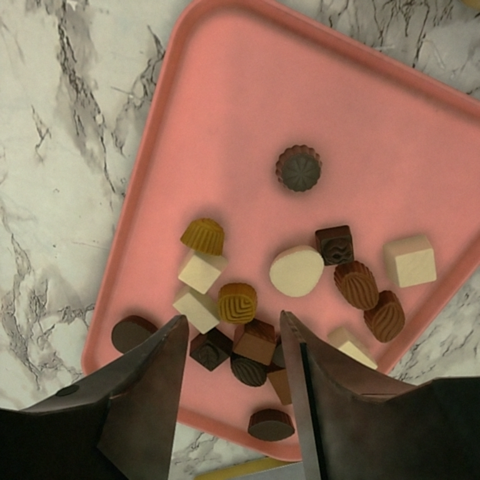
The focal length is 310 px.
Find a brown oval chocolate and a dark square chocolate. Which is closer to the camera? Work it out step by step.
Brown oval chocolate: at (389, 325), depth ≈ 21.2 cm
Dark square chocolate: at (334, 247), depth ≈ 19.1 cm
Depths: 19.1 < 21.2
Answer: dark square chocolate
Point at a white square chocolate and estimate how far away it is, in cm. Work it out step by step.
Position in the image: (416, 266)
Edge pixels: (405, 238), (415, 284)
Size in pixels = √((415 - 405)² + (284 - 238)²) = 47 px
Real size ≈ 3.0 cm
Depth = focal length × real size / size in pixels = 310 × 3.0 / 47 = 19.8 cm
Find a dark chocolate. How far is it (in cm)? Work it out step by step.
Position in the image: (283, 428)
Edge pixels: (248, 425), (293, 425)
Size in pixels = 293 - 248 = 45 px
Real size ≈ 3.8 cm
Depth = focal length × real size / size in pixels = 310 × 3.8 / 45 = 26.2 cm
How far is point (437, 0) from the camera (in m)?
0.159
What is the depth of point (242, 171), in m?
0.197
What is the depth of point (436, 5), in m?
0.159
